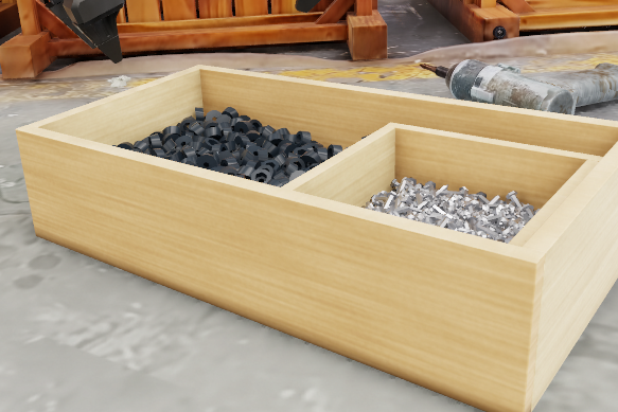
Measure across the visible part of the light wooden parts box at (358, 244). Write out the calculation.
Physical size ≈ 37.8 cm
Edge pixels: (28, 200), (615, 279)
Size in the image = √((615 - 28)² + (279 - 200)²) = 592 px
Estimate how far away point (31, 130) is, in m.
0.522
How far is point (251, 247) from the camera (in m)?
0.416
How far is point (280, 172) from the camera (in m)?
0.514
